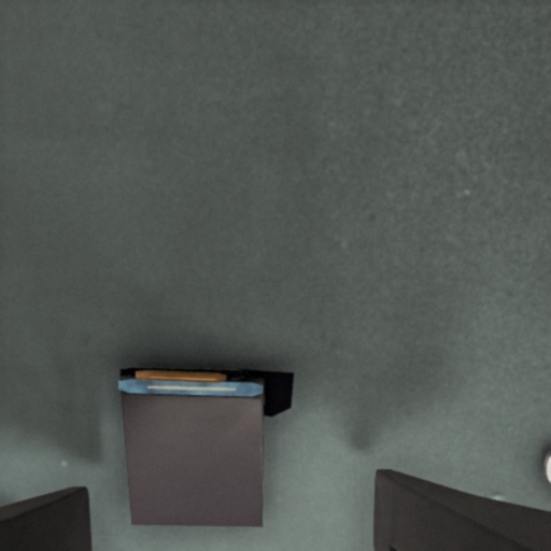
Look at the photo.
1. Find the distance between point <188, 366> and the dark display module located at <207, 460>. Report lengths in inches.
0.7 in
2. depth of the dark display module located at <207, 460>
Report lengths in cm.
12.6 cm
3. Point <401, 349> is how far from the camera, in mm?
127 mm
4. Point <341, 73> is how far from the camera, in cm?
11.7 cm
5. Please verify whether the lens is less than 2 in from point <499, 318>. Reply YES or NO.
NO
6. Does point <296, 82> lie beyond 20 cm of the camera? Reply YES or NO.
NO
